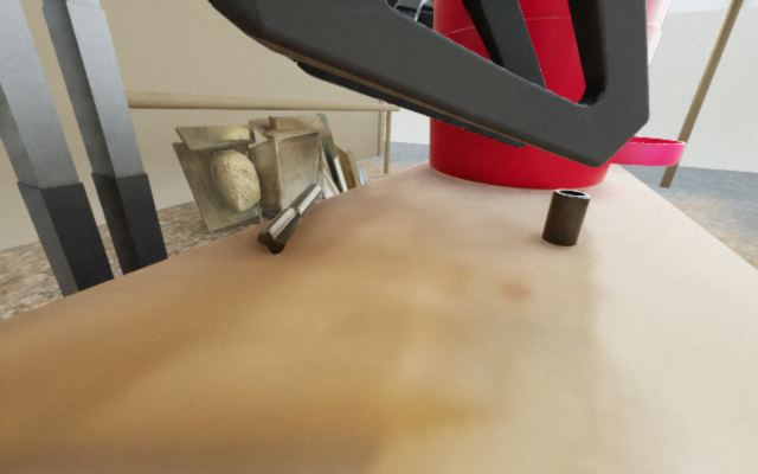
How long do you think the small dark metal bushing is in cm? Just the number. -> 1.7
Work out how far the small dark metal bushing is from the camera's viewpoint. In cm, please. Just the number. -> 8.6
